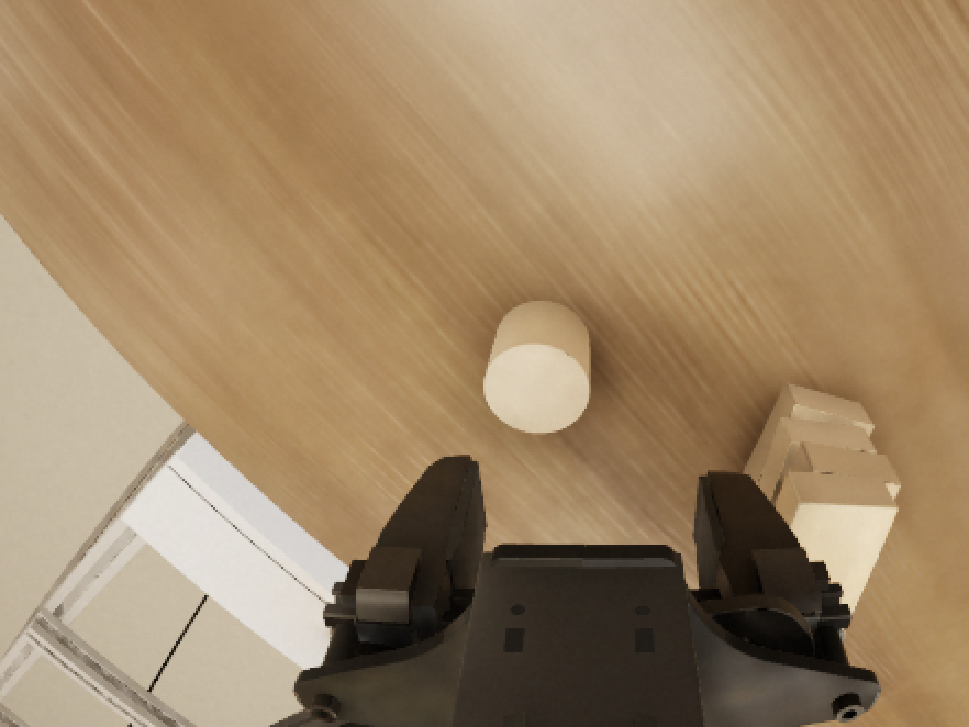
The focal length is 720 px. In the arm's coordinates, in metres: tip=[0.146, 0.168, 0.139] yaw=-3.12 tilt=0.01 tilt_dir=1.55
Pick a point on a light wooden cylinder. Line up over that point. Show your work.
Light wooden cylinder: pixel (552, 334)
Spot straight below the gripper: (591, 368)
Offset right in the image ≈ -0.011 m
Offset up in the image ≈ 0.023 m
Image right, in the arm's axes = (cos(yaw), sin(yaw)) = (cos(-3.12), sin(-3.12)) = (-1.000, -0.022)
Image up, in the arm's axes = (-sin(yaw), cos(yaw)) = (0.022, -1.000)
Move = offset right × image right + offset up × image up = -0.011 × (-1.000, -0.022) + 0.023 × (0.022, -1.000) = (0.012, -0.023) m
New position = tip + move = (0.146, 0.168) + (0.012, -0.023) = (0.158, 0.145) m
Length of the move = √(0.012² + (-0.023)²) = 0.026 m
Lined up before moving (within 0.02 m)? 0.026 ≥ 0.02, so no
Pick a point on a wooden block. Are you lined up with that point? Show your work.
Wooden block: pixel (794, 407)
Spot straight below the gripper: (591, 368)
Offset right in the image ≈ 0.063 m
Offset up in the image ≈ -0.005 m
Image right, in the arm's axes = (cos(yaw), sin(yaw)) = (cos(-3.12), sin(-3.12)) = (-1.000, -0.022)
Image up, in the arm's axes = (-sin(yaw), cos(yaw)) = (0.022, -1.000)
Move = offset right × image right + offset up × image up = 0.063 × (-1.000, -0.022) + (-0.005) × (0.022, -1.000) = (-0.063, 0.004) m
New position = tip + move = (0.146, 0.168) + (-0.063, 0.004) = (0.083, 0.172) m
Length of the move = √((-0.063)² + 0.004²) = 0.063 m
Lined up (within 0.02 m)? 0.063 ≥ 0.02, so no
